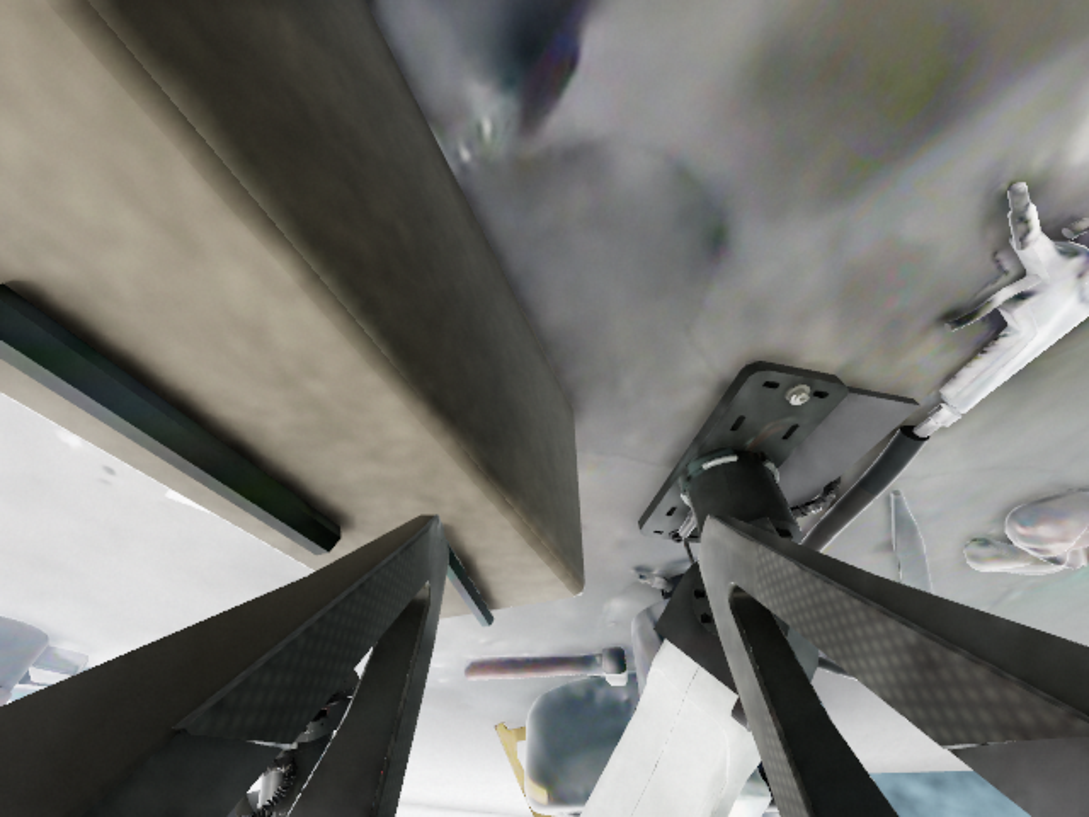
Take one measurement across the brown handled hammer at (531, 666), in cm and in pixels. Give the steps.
Physical span ~ 26.4 cm
Edges: (464, 666), (625, 666)
Span in pixels = 625 - 464 = 161 px
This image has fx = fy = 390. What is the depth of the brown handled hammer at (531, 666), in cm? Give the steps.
Depth = focal length * physical span / span in pixels = 390 * 26.4 / 161 = 64.0 cm
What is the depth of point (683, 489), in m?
0.31
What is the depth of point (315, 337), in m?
0.09
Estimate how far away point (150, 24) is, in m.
0.06
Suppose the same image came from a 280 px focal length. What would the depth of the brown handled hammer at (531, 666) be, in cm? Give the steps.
Depth = focal length * physical span / span in pixels = 280 * 26.4 / 161 = 45.9 cm
